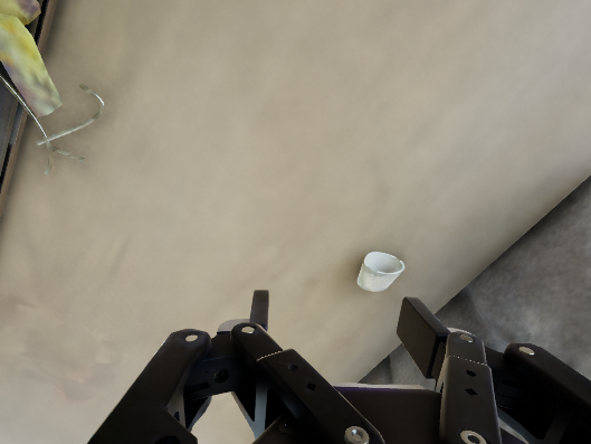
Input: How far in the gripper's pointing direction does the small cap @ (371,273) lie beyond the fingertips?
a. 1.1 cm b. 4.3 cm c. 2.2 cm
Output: b
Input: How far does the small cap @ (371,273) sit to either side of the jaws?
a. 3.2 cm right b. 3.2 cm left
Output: a
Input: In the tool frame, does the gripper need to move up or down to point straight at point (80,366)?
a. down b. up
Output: a
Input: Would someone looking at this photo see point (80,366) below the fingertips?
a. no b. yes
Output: b
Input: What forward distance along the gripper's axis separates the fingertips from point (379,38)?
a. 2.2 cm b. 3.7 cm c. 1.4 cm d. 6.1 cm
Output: b
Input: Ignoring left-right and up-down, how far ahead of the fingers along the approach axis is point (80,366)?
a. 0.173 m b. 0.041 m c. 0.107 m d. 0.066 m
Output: c
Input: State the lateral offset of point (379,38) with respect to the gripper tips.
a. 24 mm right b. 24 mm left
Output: a
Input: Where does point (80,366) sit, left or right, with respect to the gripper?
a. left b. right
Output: a
